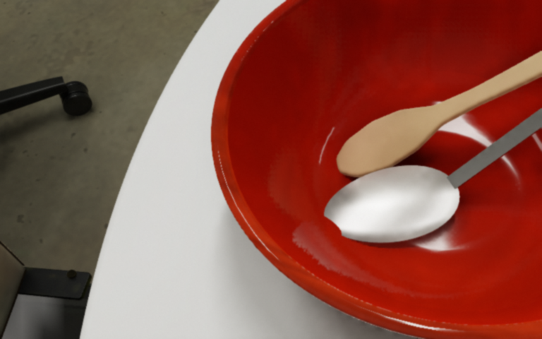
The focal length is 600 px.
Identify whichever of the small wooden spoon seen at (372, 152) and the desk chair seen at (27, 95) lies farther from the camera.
desk chair
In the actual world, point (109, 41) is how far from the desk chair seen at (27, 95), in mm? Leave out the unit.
277
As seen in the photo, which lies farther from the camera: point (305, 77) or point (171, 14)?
point (171, 14)
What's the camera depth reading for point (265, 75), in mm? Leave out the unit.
234
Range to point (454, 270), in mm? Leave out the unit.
222
